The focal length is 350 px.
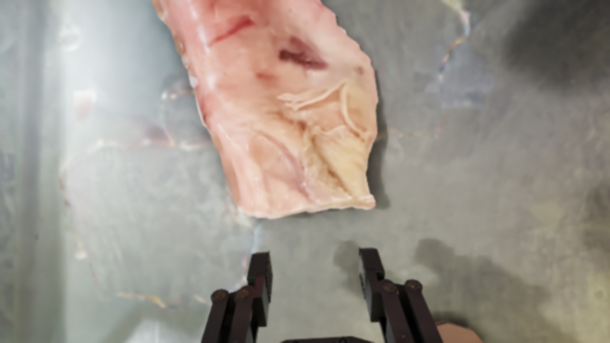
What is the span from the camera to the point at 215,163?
0.23 m

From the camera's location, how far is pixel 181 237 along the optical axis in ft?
0.76

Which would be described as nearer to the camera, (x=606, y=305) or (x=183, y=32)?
(x=183, y=32)

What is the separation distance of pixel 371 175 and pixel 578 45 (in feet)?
0.49

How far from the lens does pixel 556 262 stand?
0.23 meters

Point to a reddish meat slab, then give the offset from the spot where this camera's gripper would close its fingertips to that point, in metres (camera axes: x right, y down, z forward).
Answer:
[307, 97], offset (-0.004, -0.087, 0.023)

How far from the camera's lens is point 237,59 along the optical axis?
0.632ft

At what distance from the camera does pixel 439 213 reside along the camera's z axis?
22.9cm

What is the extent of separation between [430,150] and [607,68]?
11.9 centimetres

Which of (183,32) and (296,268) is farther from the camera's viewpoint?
(296,268)

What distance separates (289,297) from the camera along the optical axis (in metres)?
0.24

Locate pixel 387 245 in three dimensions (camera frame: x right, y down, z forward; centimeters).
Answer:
(5.4, 4.8, 23.1)

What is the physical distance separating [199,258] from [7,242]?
128 mm

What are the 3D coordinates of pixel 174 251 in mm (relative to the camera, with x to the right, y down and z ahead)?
(-86, 53, 234)

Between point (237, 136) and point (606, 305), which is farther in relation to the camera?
point (606, 305)

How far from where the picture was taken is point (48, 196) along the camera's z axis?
231 millimetres

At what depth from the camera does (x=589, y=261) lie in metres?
0.23

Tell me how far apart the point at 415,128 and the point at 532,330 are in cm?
15.8
